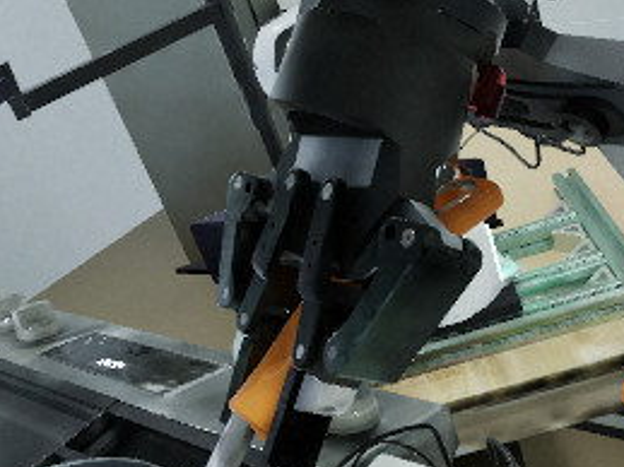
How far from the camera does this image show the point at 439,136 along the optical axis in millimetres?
306

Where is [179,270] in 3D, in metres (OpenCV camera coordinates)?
(-0.215, 0.065, 1.456)

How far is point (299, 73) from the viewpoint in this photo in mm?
314

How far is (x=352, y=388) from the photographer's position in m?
0.31

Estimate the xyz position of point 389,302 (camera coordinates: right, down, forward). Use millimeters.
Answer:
(25, 22, 279)

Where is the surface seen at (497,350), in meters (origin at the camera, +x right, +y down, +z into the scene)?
(0.226, 0.143, 1.057)

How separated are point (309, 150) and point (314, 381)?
0.09 m

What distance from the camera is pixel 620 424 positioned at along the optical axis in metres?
1.88

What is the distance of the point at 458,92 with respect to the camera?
307 mm

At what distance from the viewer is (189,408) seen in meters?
0.79

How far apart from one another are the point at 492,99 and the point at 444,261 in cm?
7.0

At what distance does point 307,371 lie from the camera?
0.31 meters

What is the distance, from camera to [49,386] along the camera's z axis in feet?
2.87

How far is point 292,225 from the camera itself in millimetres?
337
